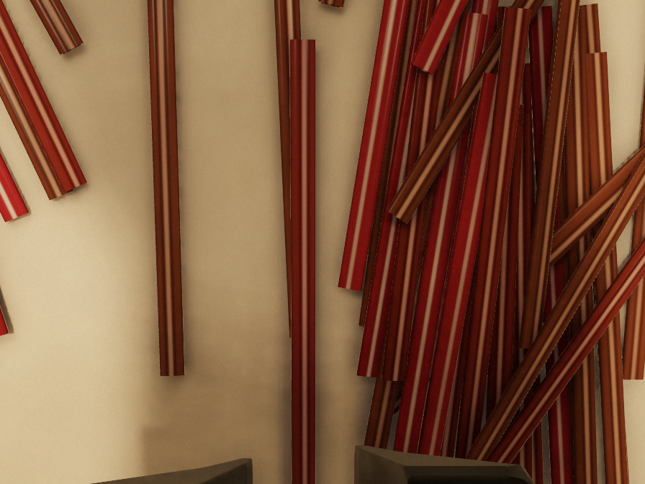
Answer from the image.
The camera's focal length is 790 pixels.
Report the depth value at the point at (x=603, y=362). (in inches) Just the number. 8.1
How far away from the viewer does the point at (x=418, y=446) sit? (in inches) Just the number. 8.0
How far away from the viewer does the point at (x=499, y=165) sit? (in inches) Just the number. 7.4
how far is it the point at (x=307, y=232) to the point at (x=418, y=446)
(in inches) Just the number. 2.4
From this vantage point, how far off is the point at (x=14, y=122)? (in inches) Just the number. 7.2
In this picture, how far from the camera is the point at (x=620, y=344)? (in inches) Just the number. 8.1
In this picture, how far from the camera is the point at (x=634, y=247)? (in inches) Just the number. 8.1
